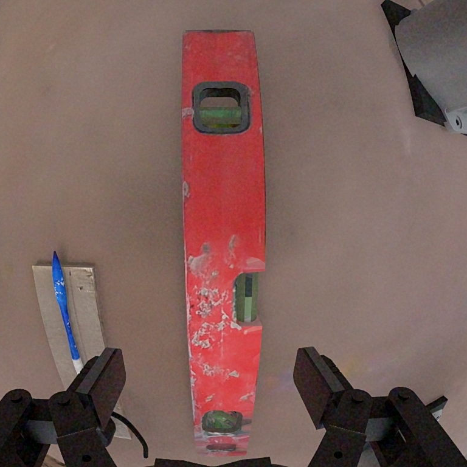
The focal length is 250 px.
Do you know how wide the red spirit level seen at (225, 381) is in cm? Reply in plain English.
The estimated width of the red spirit level seen at (225, 381) is 5.9cm.
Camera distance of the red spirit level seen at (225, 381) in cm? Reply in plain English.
The range from the camera to the red spirit level seen at (225, 381) is 19.0cm.
